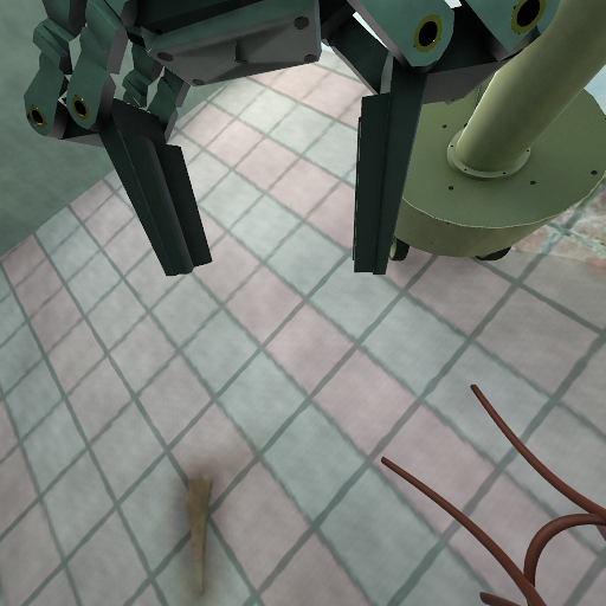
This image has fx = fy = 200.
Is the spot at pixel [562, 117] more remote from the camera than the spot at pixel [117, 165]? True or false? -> True
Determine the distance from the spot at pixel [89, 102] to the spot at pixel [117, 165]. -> From the spot at pixel [89, 102] to the spot at pixel [117, 165] it is 18 mm.
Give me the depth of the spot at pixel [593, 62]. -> Along the camera's viewing axis, the spot at pixel [593, 62] is 335 mm out.
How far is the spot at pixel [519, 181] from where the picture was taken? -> The spot at pixel [519, 181] lies at roughly 530 mm from the camera.
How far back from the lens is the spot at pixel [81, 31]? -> The distance between the camera and the spot at pixel [81, 31] comes out to 62 mm.
